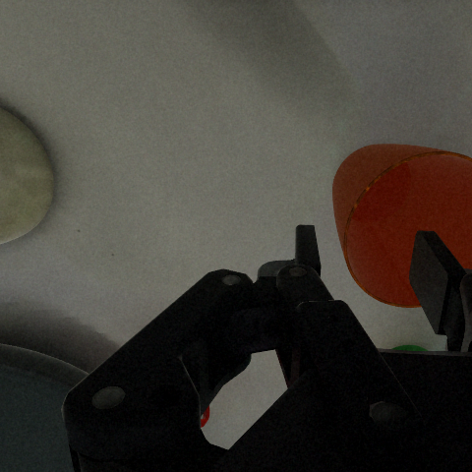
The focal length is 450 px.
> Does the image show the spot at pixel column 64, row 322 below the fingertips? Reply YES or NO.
YES.
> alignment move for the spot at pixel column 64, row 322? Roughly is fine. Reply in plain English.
Move 17 centimetres left and 9 centimetres down to align with the spot at pixel column 64, row 322.
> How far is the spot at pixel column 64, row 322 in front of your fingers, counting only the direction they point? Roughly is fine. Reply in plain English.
It's 8 centimetres.
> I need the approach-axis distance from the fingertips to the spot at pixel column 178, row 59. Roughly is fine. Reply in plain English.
The spot at pixel column 178, row 59: 10 centimetres.
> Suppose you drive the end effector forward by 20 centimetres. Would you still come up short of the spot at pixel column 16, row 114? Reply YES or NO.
NO.
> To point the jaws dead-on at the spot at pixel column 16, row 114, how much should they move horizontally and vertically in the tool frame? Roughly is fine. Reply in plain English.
17 centimetres left and 4 centimetres up to line up with the spot at pixel column 16, row 114.
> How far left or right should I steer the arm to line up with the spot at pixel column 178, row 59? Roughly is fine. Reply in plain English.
That's 9 centimetres left.
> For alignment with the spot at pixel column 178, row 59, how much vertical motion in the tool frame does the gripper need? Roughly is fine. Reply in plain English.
Jog 7 centimetres up.
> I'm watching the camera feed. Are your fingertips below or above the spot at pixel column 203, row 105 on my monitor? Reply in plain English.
The fingertips appear below the spot at pixel column 203, row 105 in the shot.
